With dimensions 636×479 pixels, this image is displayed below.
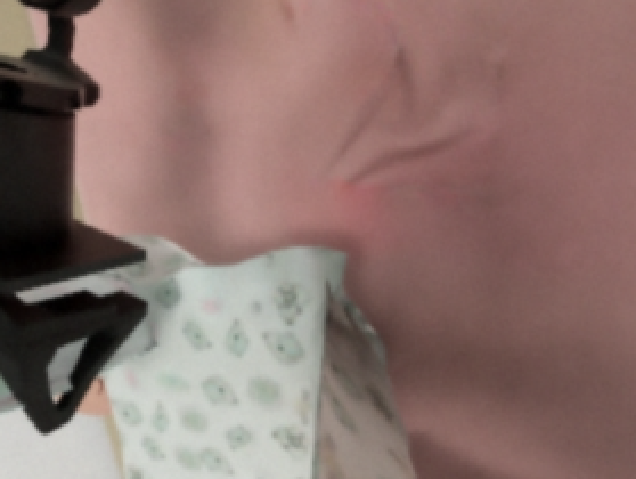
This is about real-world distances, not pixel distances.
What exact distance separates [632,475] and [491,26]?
0.23 m

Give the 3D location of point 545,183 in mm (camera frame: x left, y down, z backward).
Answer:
(-109, -26, -194)

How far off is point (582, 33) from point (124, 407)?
35.2cm

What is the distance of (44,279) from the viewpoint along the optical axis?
0.622ft

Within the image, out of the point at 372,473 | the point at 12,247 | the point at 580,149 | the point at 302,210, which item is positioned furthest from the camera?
the point at 302,210

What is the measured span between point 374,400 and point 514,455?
0.11 m

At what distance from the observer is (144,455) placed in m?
0.32

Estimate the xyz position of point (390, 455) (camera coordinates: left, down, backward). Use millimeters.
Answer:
(-28, 83, -150)

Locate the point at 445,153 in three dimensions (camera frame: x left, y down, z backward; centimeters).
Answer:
(-6.9, -4.3, -22.7)

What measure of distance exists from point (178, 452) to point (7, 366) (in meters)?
0.15

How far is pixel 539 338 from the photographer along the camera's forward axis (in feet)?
0.67

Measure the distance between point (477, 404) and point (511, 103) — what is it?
166mm

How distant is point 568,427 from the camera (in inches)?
7.81

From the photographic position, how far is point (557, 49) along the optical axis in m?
0.18

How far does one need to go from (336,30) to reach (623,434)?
10.44 inches

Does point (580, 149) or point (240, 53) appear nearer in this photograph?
point (580, 149)

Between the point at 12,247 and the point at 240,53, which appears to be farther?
the point at 240,53

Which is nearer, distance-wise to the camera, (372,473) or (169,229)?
(372,473)

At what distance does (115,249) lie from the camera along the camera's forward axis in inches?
8.89

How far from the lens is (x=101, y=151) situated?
1.531 feet

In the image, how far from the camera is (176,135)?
38.2 cm

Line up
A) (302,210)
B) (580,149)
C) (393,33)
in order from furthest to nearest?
(302,210), (393,33), (580,149)

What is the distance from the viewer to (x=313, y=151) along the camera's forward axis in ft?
0.95
